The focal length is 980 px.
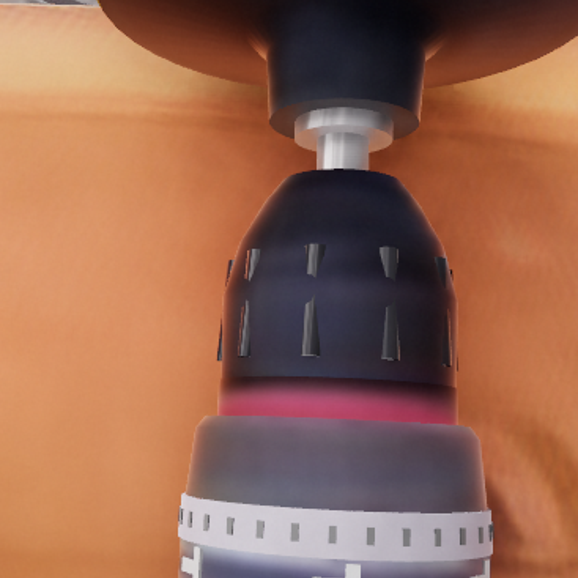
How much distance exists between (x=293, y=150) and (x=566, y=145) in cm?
6.0

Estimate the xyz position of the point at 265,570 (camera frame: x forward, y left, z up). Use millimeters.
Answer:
(138, 3, -39)

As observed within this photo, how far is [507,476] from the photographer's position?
0.200 metres

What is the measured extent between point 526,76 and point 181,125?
7.9 centimetres

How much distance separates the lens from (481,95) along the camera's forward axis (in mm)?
222

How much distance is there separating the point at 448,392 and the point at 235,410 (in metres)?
0.033

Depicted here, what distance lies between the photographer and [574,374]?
20.6 centimetres

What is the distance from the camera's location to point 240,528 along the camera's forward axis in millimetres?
141

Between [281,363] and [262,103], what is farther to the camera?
[262,103]

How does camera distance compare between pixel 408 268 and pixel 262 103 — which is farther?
pixel 262 103

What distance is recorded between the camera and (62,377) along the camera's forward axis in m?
0.201

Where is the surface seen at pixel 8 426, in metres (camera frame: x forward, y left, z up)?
(0.197, 0.057, -0.028)

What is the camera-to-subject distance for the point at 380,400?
0.477 ft

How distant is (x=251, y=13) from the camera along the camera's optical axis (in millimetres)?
166

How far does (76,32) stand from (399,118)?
0.091 meters

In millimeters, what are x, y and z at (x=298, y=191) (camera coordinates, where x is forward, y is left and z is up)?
(158, -1, 16)

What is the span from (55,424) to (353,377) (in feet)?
0.258

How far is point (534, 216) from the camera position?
0.215 metres

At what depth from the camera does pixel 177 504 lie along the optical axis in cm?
19.5
